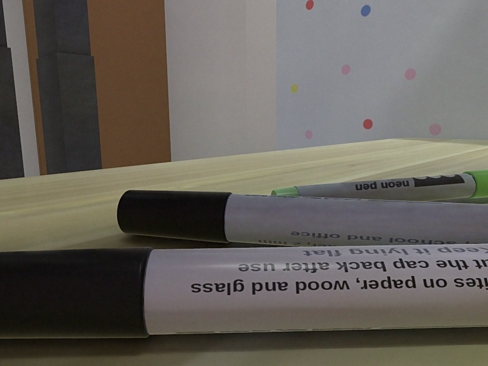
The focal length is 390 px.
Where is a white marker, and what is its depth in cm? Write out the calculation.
Pixel: (368, 280)
Edges: (314, 246), (316, 330)
Span in the image = √((316 - 314)² + (330 - 246)²) = 84 px
Real span ≈ 1.5 cm
Distance from the camera = focal length × real span / span in the image = 390 × 1.5 / 84 = 7.0 cm
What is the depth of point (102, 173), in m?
0.301
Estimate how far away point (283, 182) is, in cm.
25.1
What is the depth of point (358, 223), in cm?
11.4
